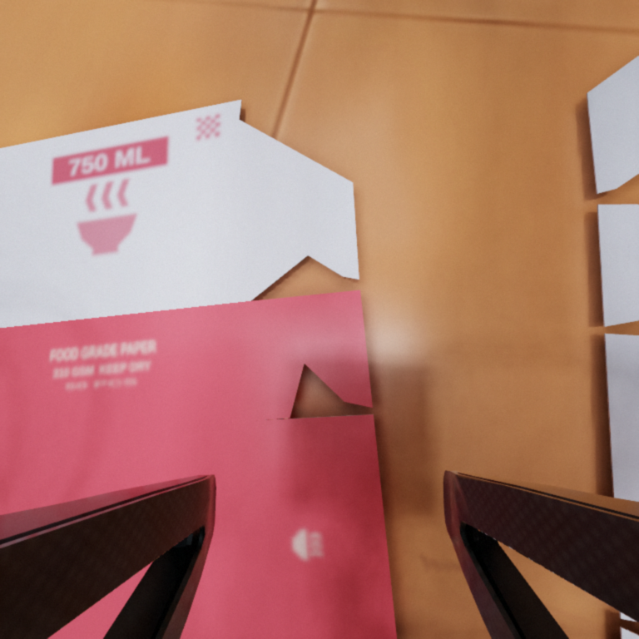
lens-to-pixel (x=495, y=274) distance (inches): 5
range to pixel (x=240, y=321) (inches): 5
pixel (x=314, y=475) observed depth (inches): 5
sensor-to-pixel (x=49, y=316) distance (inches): 6
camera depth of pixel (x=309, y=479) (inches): 5
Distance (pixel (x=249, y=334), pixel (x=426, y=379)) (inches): 4
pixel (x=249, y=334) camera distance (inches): 5
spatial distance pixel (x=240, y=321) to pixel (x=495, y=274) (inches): 5
